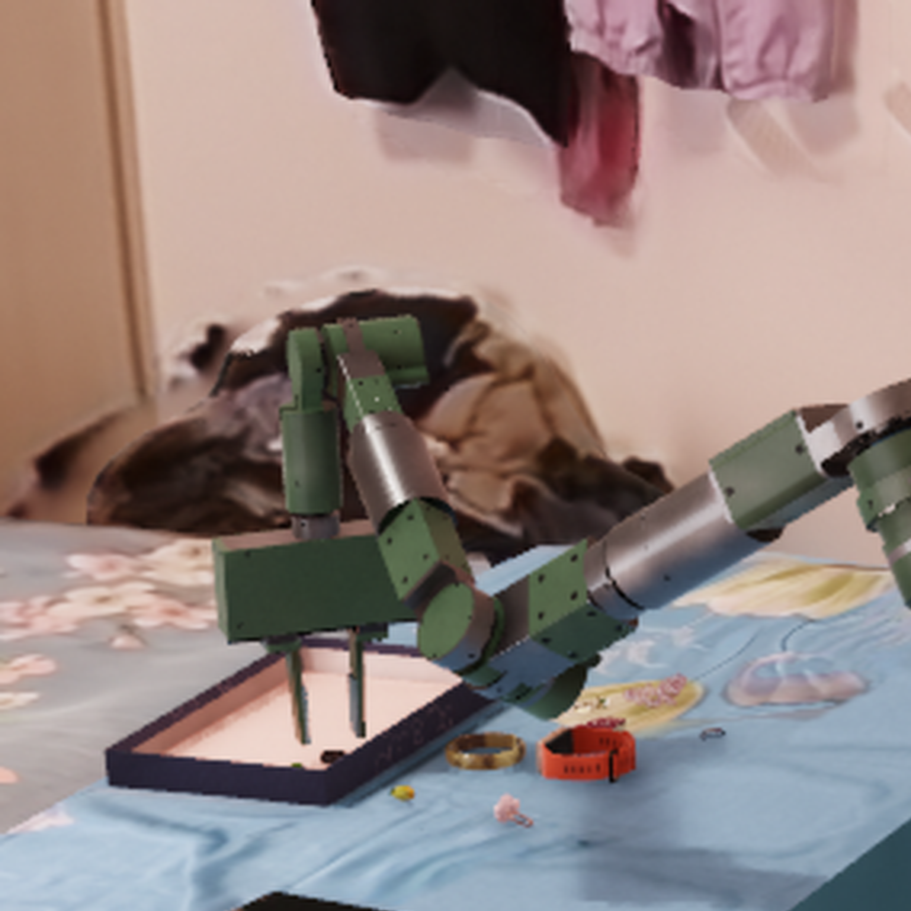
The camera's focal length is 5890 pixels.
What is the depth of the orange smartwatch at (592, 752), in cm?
444.8
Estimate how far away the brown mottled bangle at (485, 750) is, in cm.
447.3
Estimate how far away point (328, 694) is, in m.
4.683
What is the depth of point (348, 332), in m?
4.414
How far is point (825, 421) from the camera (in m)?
4.026
